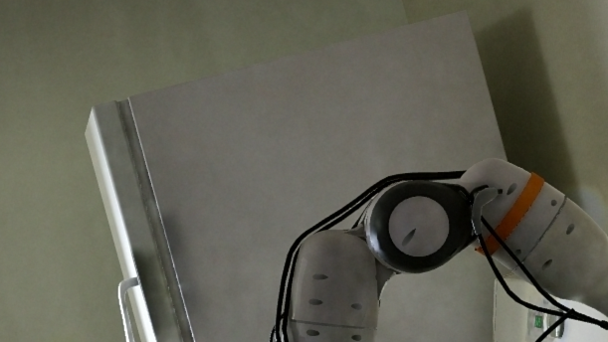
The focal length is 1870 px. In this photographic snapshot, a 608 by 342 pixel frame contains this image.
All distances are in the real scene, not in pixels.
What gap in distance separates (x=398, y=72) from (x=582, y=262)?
4.821 ft

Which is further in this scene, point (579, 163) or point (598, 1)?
point (579, 163)

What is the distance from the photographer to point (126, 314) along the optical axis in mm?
3512

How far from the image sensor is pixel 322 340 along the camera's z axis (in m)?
2.124

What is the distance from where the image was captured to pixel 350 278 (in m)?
2.133

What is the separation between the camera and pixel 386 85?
357.3cm

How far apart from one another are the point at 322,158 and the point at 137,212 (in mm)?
364

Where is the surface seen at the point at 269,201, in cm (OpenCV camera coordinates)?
(-6.6, 5.7, 353.3)

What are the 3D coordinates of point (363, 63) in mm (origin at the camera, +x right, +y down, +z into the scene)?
(114, -206, 3569)

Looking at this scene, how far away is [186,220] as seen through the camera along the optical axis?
351.1cm

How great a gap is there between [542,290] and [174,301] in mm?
1453

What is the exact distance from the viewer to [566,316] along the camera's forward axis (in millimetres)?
1731

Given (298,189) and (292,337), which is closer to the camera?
(292,337)

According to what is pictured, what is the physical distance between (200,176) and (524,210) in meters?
1.452

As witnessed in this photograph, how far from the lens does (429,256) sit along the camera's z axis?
6.840ft

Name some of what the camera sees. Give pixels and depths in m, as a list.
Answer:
- flat panel (142, 283): 3.495 m

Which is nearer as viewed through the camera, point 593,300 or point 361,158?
point 593,300

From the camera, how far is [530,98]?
12.500 ft
